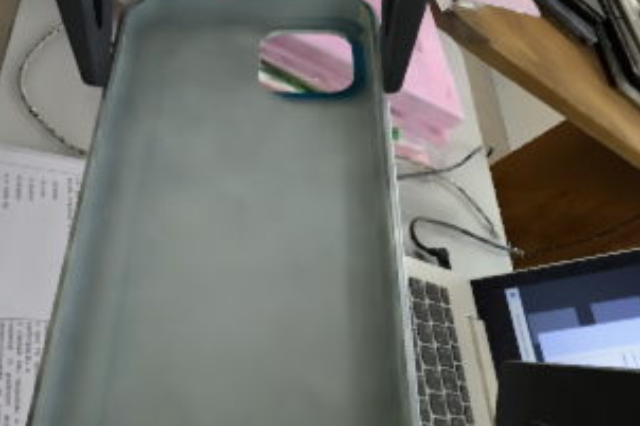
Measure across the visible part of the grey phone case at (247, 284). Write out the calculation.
Actual size ≈ 7.7 cm
Opposite edges: (57, 287), (406, 283)
Apparent size = sqrt((406 - 57)^2 + (287 - 283)^2) = 349 px
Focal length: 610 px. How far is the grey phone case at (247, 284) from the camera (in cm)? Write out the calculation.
Distance from the camera = focal length * actual size / apparent size = 610 * 7.7 / 349 = 13.5 cm
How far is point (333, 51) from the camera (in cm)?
49.3
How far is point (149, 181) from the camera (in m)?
0.163
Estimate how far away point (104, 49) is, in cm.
16.8
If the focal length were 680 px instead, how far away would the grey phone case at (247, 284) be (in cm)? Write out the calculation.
Distance from the camera = focal length * actual size / apparent size = 680 * 7.7 / 349 = 15.0 cm
